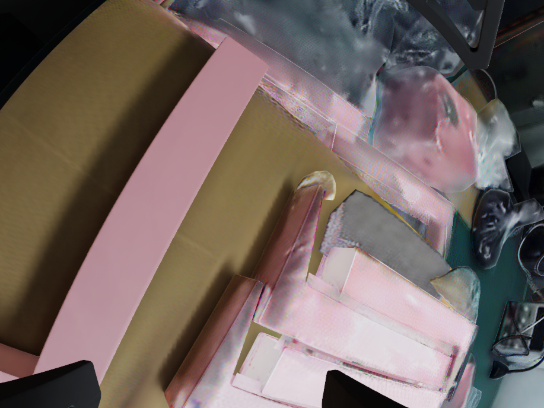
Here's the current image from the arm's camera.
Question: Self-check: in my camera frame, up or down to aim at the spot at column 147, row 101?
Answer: up

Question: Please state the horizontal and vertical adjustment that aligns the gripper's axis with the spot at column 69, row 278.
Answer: left 0.104 m; down 0.014 m

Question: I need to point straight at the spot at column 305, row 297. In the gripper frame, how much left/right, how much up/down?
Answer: right 0.053 m; down 0.033 m

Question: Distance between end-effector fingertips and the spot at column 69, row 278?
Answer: 0.148 m

